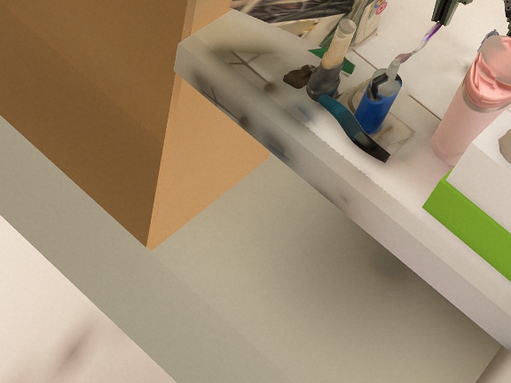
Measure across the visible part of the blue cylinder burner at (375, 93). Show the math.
Actual span ≈ 4.8 cm
Edge pixels: (366, 89), (392, 102)
Span in the image = √((392 − 366)² + (102 − 89)²) = 29 px
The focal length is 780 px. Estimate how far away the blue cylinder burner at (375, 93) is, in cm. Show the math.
Distance = focal length × actual span / span in the image = 780 × 4.8 / 29 = 129.1 cm
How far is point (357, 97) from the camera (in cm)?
135.3
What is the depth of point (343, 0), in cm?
132.2
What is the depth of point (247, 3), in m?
1.39
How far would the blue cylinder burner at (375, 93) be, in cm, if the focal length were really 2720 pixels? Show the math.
Distance = focal length × actual span / span in the image = 2720 × 4.8 / 29 = 450.2 cm
